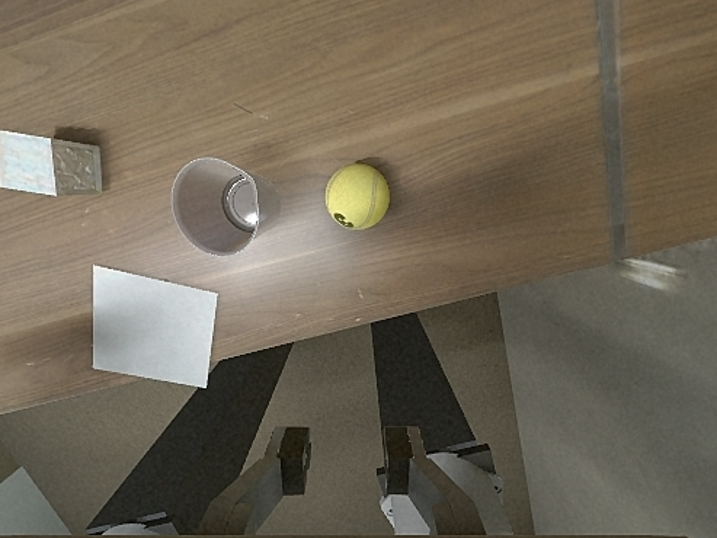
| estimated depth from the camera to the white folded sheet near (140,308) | 369 mm |
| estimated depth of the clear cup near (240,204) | 333 mm |
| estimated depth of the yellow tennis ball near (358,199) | 271 mm |
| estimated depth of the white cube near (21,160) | 273 mm |
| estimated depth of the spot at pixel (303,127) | 315 mm |
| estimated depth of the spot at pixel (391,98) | 307 mm |
